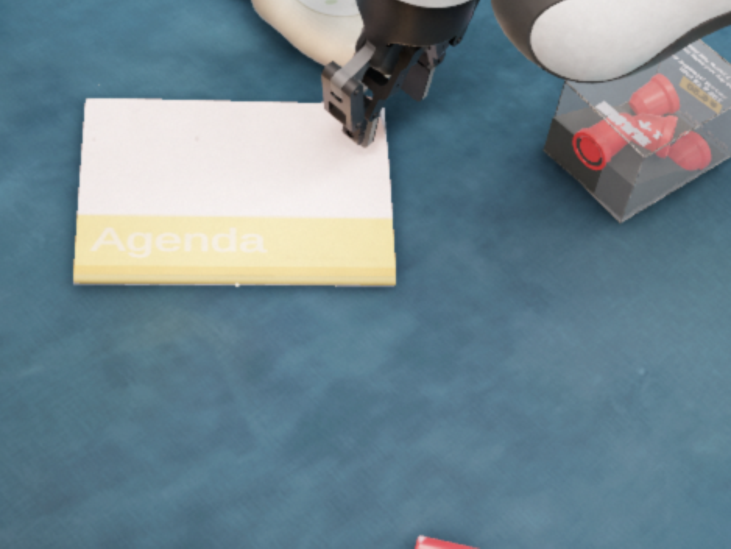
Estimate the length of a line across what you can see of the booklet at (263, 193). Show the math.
Actual size ~ 20.5 cm
Edge pixels: (79, 190), (391, 196)
Apparent size = sqrt((391 - 79)**2 + (196 - 190)**2) = 312 px
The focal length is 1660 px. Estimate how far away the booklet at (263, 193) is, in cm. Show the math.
Depth = focal length * actual size / apparent size = 1660 * 20.5 / 312 = 109.1 cm
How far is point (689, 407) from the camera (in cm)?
106.3
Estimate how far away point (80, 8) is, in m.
1.190
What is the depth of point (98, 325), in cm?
103.9
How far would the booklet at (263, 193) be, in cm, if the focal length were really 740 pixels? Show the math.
Depth = focal length * actual size / apparent size = 740 * 20.5 / 312 = 48.6 cm
